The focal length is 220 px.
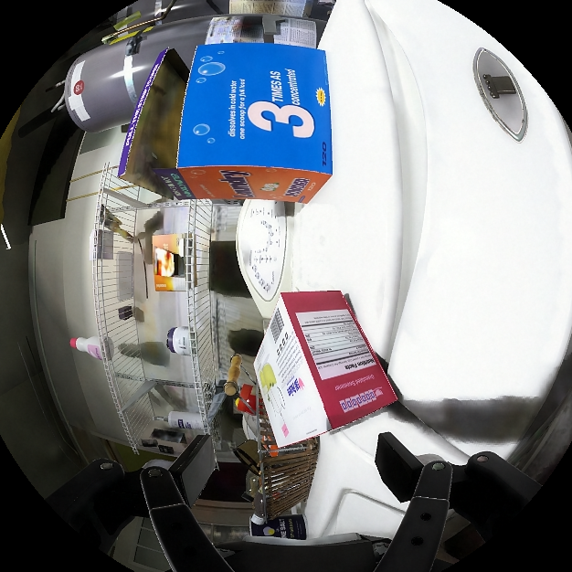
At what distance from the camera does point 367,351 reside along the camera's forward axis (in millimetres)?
177

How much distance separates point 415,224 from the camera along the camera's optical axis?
15.3cm

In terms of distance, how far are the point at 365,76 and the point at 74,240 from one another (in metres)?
1.404

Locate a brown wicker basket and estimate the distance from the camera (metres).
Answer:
(291, 497), 0.307 metres

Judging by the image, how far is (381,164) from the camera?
0.515ft

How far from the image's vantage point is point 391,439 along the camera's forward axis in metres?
0.079

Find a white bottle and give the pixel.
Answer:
(86,346)

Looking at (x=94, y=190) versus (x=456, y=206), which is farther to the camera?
(x=94, y=190)

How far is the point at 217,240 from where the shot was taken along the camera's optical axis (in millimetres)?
921

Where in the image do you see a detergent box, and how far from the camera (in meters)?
(269, 146), 0.253 meters

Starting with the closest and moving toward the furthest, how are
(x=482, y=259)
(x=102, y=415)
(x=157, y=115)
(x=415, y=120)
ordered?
(x=482, y=259) → (x=415, y=120) → (x=157, y=115) → (x=102, y=415)

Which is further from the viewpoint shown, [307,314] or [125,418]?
[125,418]

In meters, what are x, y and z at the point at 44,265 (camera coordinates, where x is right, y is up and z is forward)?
(-1.482, 0.128, 0.779)

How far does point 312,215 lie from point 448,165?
274 millimetres

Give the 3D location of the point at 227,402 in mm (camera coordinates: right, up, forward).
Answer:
(-293, -586, 992)

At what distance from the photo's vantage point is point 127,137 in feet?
0.719

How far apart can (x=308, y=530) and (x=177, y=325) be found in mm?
926

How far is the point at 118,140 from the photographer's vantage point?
79.1cm

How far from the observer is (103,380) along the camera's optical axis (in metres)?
0.896
